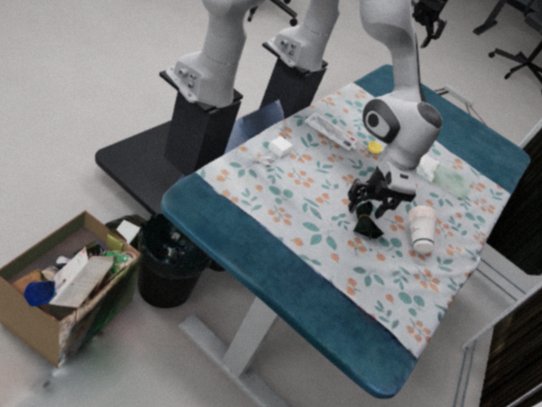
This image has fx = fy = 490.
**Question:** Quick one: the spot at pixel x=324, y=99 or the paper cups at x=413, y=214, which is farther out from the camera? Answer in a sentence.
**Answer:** Between the paper cups at x=413, y=214 and the spot at pixel x=324, y=99, the more distant from the lens is the spot at pixel x=324, y=99.

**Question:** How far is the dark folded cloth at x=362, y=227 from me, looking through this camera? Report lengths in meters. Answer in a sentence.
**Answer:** The distance between the lens and the dark folded cloth at x=362, y=227 is 1.27 m.

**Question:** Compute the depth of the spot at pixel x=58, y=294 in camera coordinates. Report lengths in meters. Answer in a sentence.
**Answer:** The distance between the lens and the spot at pixel x=58, y=294 is 1.33 m.

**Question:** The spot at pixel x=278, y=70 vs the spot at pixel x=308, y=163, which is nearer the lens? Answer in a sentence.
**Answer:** Of the spot at pixel x=278, y=70 and the spot at pixel x=308, y=163, the one in front from the camera's view is the spot at pixel x=308, y=163.

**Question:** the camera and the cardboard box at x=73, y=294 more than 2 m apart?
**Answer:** No.

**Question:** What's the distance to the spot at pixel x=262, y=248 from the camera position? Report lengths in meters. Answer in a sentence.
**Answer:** From the lens, the spot at pixel x=262, y=248 is about 1.15 m away.

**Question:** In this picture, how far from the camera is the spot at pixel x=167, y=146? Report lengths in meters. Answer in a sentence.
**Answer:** From the lens, the spot at pixel x=167, y=146 is about 1.63 m away.

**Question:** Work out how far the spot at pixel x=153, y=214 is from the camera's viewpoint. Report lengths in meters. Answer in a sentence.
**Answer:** The spot at pixel x=153, y=214 appears at a camera distance of 1.86 m.

